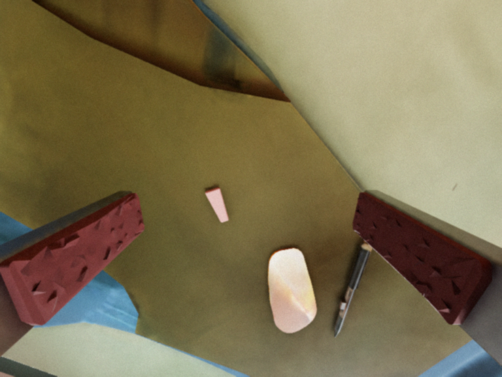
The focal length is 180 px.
**How far would the fingers have to move in a straight line to touch the black pen located at x=361, y=260? Measure in inches. Roughly is fine.**
8

**Report the distance the point at x=75, y=72 lies ahead of the fingertips along the gripper's heading. Measure in inches. Roughly is fine.**
3

**For a straight-on approach to the point at x=75, y=72, what lateral and vertical repositioning does the gripper need first? Measure in inches. Roughly is fine.**
5 left, 3 up

